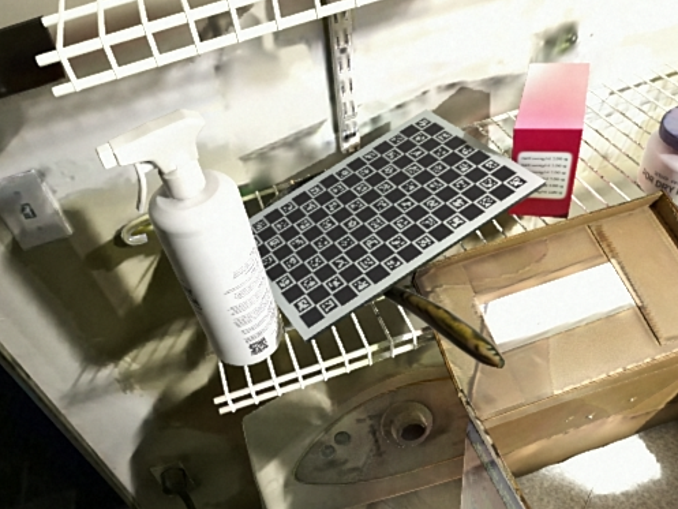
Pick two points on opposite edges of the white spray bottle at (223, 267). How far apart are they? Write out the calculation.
True size: about 7.6 cm
Endpoints: (181, 284), (259, 254)
Size in pixels = sqrt((259 - 181)^2 + (284 - 254)^2) = 84 px
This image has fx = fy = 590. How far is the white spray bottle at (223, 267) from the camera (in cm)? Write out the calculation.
Distance = focal length * true size / size in pixels = 590 * 7.6 / 84 = 53.4 cm
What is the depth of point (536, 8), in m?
0.765
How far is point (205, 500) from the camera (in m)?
1.396
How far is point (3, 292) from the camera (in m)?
0.843
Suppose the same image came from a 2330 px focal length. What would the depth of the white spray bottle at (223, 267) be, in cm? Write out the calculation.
Distance = focal length * true size / size in pixels = 2330 * 7.6 / 84 = 210.8 cm
